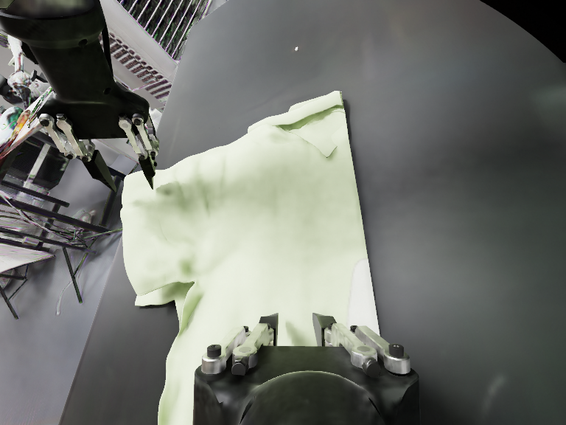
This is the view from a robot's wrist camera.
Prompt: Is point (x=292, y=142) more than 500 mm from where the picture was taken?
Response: Nope.

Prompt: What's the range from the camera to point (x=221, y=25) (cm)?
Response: Depth: 58.2 cm.

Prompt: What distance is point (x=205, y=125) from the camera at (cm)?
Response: That's 44.8 cm.

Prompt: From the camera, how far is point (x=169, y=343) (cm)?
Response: 30.2 cm.

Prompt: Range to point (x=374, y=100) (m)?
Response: Estimated at 0.292 m.

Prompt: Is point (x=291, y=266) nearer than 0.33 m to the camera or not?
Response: Yep.

